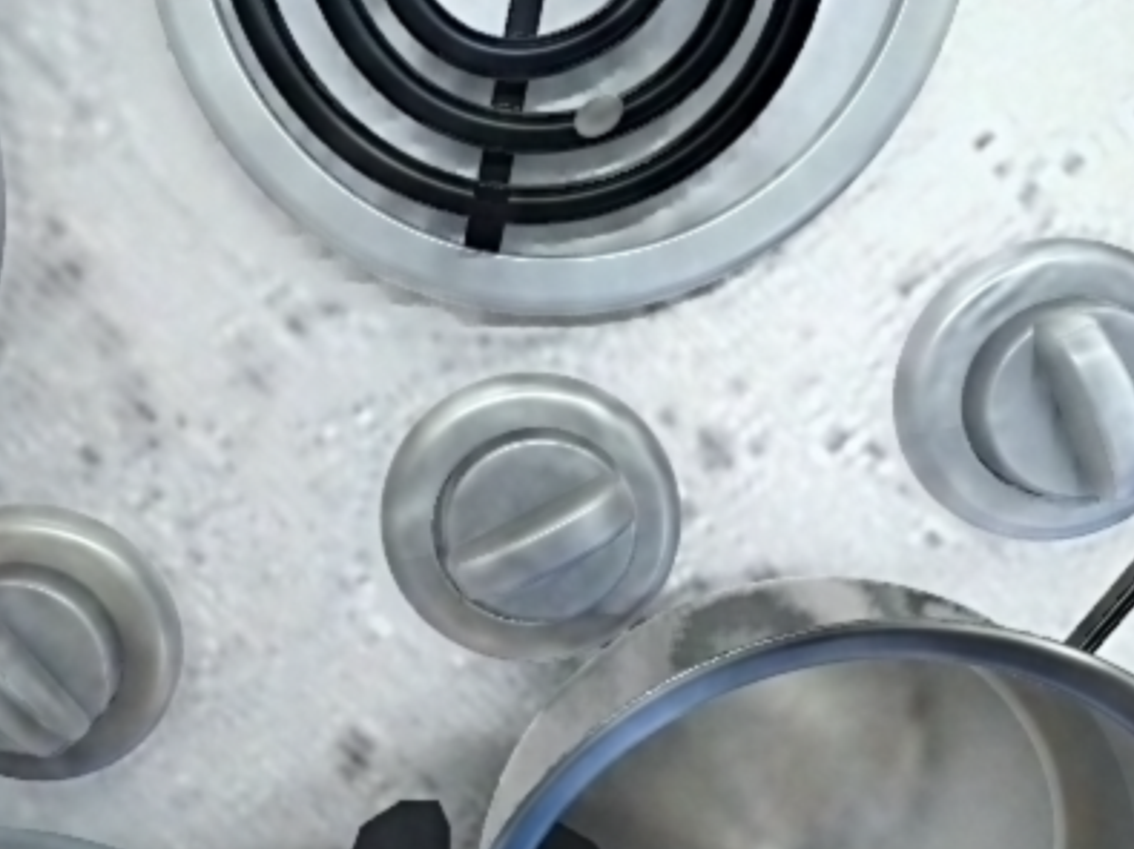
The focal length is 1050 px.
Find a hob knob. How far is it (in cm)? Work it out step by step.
Pixel: (1089, 402)
Edge pixels: (1035, 492), (1114, 304)
Size in pixels = √((1114 − 1035)² + (492 − 304)²) = 204 px
True size ≈ 3.4 cm
Distance = focal length × true size / size in pixels = 1050 × 3.4 / 204 = 17.5 cm
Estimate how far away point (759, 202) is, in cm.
16.9
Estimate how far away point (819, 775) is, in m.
0.14
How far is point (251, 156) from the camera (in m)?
0.17
